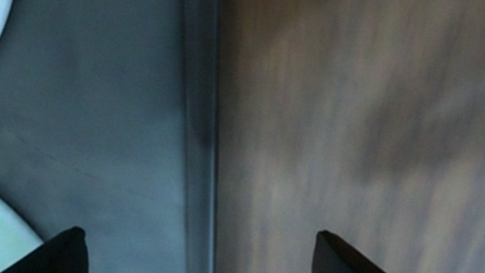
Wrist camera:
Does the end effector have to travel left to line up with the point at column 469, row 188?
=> no
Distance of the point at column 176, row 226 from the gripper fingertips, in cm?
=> approx. 3.8 cm
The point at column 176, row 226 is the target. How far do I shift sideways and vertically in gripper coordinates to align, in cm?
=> 1.0 cm to the left, then 1.9 cm down
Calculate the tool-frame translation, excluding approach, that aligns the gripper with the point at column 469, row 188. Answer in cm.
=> 6.7 cm to the right, then 1.1 cm up
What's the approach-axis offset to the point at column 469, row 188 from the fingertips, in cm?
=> approx. 1.1 cm
